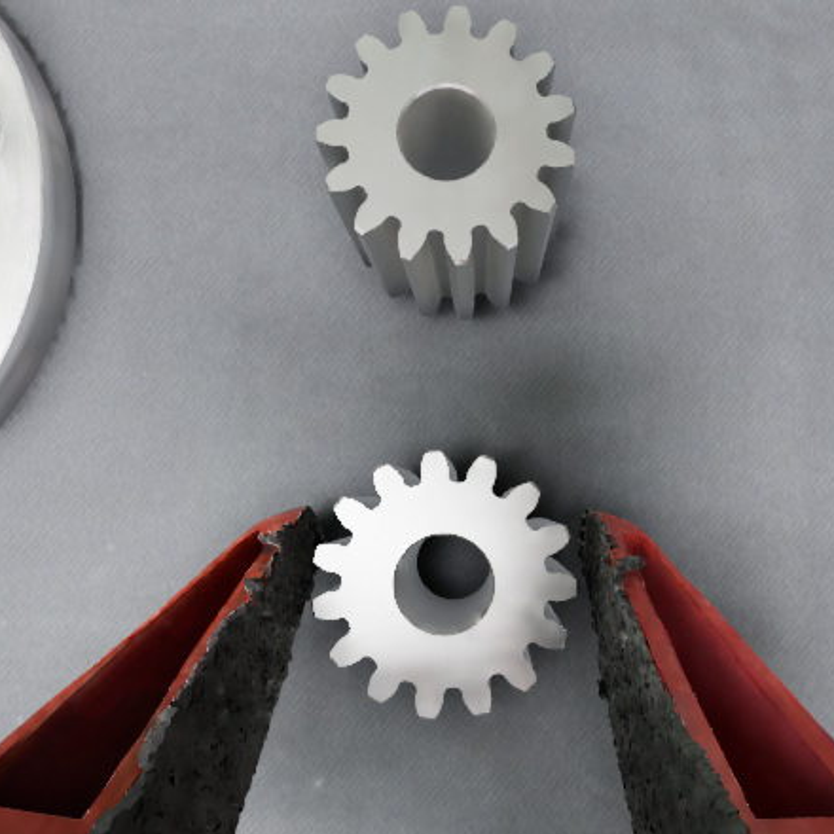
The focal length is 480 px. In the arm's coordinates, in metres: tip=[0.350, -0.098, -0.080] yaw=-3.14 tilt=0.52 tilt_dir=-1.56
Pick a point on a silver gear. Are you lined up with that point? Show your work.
Silver gear: at (488, 133)
Going straight down, the gripper lands at: (453, 536)
Offset right in the picture ≈ 0.006 m
Offset up in the picture ≈ 0.070 m
Picture right, in the arm's axes = (cos(yaw), sin(yaw)) = (cos(-3.14), sin(-3.14)) = (-1.000, -0.002)
Picture up, in the arm's axes = (-sin(yaw), cos(yaw)) = (0.002, -1.000)
Move = offset right × picture right + offset up × picture up = 0.006 × (-1.000, -0.002) + 0.070 × (0.002, -1.000) = (-0.006, -0.070) m
New position = tip + move = (0.350, -0.098) + (-0.006, -0.070) = (0.344, -0.168) m
Length of the move = √((-0.006)² + (-0.070)²) = 0.070 m
Lined up (within 0.02 m)? 0.070 ≥ 0.02, so no
